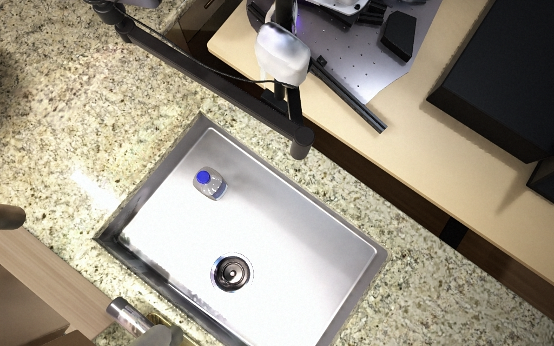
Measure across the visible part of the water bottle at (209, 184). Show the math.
True span ≈ 6.3 cm
Opposite edges: (202, 193), (218, 173)
Span in the image = sqrt((218 - 202)^2 + (193 - 173)^2) = 26 px
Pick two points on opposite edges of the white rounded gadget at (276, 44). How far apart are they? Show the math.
True span ≈ 6.8 cm
Opposite edges: (254, 49), (300, 40)
Span in the image = sqrt((300 - 254)^2 + (49 - 40)^2) = 47 px
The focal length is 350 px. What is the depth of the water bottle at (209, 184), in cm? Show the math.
Depth = focal length * true span / span in the image = 350 * 6.3 / 26 = 84.8 cm
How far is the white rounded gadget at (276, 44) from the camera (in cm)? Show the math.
Depth = focal length * true span / span in the image = 350 * 6.8 / 47 = 50.6 cm
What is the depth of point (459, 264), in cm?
78.2
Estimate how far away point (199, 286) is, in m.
0.916
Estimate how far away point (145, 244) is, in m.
0.931
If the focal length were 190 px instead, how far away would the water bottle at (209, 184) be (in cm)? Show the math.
Depth = focal length * true span / span in the image = 190 * 6.3 / 26 = 46.0 cm
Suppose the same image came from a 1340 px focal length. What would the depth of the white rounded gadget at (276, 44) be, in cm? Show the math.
Depth = focal length * true span / span in the image = 1340 * 6.8 / 47 = 193.9 cm
